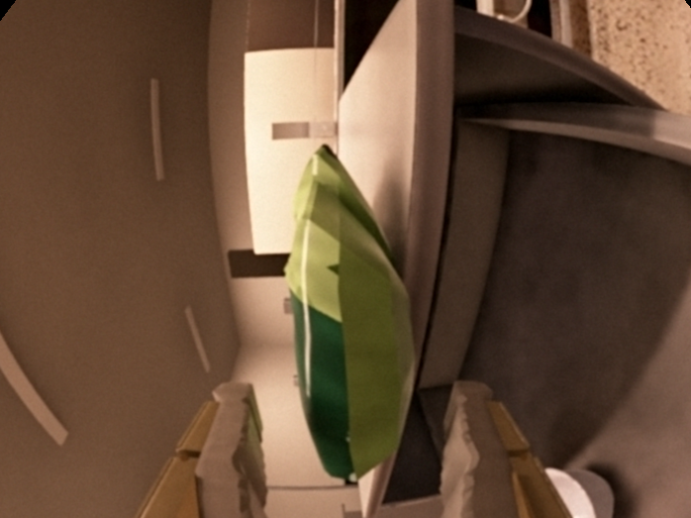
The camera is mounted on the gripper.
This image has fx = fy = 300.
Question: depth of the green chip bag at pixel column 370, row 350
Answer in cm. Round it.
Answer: 10

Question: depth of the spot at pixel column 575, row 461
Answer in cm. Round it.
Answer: 20

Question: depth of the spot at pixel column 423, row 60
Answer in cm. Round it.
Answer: 11

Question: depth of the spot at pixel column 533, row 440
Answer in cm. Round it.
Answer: 29

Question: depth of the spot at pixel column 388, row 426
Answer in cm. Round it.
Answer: 10

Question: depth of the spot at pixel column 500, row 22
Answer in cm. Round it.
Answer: 12

